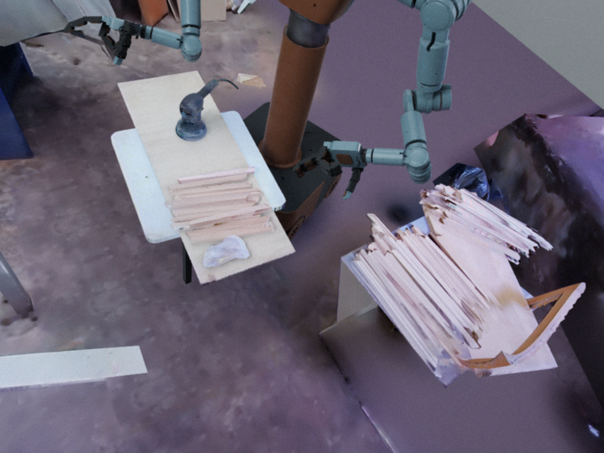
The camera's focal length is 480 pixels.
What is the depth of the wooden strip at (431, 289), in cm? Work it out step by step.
True size: about 43.1 cm
Edge pixels: (383, 236), (478, 340)
Size in pixels = sqrt((478 - 383)^2 + (340 - 236)^2) = 141 px
Distance from the camera = focal length * true size / size in pixels = 480 * 43.1 / 141 = 146.7 cm
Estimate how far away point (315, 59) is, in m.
1.603
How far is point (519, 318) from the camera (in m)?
1.554
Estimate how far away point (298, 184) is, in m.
1.986
